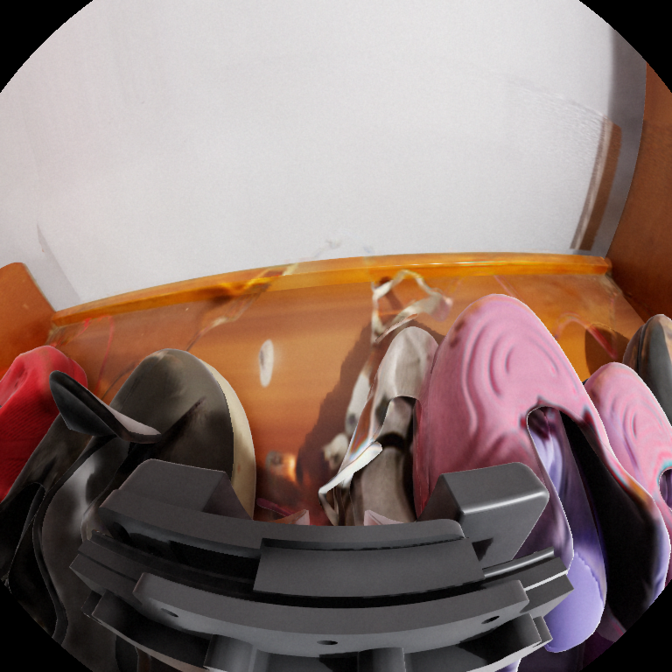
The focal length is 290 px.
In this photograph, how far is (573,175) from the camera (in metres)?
0.28

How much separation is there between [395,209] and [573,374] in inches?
11.94

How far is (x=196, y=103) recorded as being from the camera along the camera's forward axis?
22.9 cm

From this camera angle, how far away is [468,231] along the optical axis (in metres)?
0.37

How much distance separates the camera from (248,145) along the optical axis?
0.914ft

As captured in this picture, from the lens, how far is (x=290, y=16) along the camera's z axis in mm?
163

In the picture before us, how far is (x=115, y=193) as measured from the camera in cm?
29.1

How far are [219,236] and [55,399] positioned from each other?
1.083 ft

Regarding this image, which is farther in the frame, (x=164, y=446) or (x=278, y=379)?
(x=278, y=379)

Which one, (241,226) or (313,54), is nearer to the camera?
(313,54)

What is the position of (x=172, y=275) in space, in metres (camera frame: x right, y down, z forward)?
(-0.265, -0.099, 0.405)

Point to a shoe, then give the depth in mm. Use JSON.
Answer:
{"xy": [363, 472], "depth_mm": 168}

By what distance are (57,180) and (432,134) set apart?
0.56 meters

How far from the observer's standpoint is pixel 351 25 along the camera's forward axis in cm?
17.5

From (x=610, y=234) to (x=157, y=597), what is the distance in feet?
2.22

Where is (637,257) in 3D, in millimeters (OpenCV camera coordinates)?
(432, -112, 233)

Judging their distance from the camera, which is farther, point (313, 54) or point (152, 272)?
point (152, 272)

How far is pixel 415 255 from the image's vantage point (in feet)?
1.06
